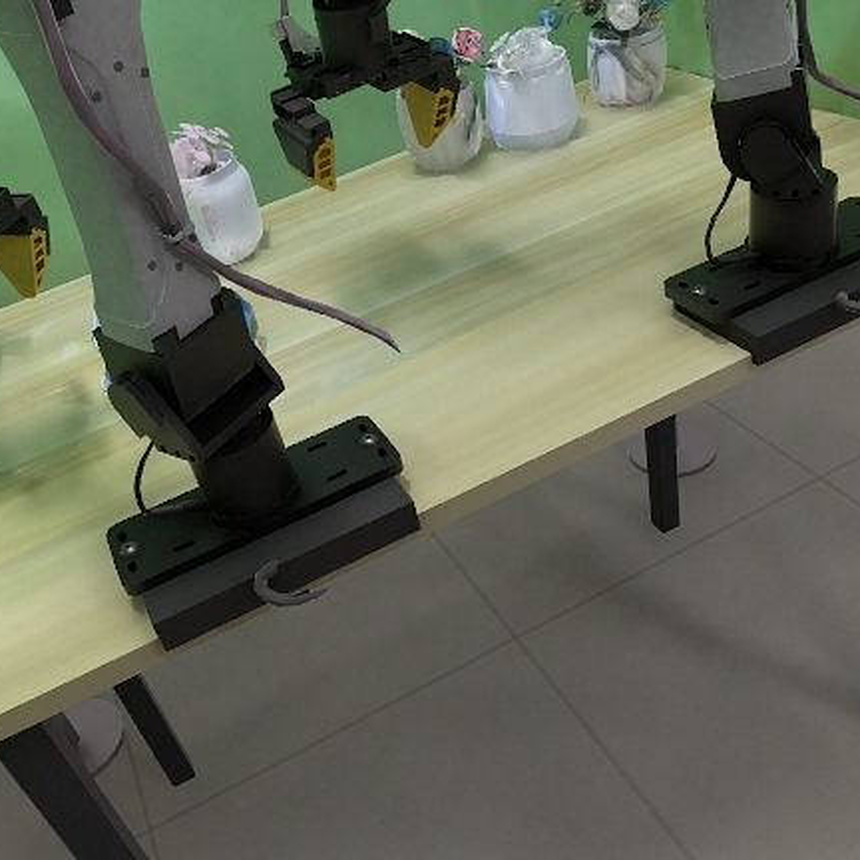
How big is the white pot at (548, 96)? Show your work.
Physical span ~ 12.8 cm
Edges: (515, 31), (539, 149)
Span in pixels = sqrt((539 - 515)**2 + (149 - 31)**2) = 120 px
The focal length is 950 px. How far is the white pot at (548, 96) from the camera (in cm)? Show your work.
Distance = focal length * physical span / span in pixels = 950 * 12.8 / 120 = 101.3 cm
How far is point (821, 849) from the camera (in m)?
1.134
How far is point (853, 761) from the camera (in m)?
1.212
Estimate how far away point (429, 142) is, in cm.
83.4
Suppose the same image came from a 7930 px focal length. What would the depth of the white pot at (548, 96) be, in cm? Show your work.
Distance = focal length * physical span / span in pixels = 7930 * 12.8 / 120 = 845.9 cm
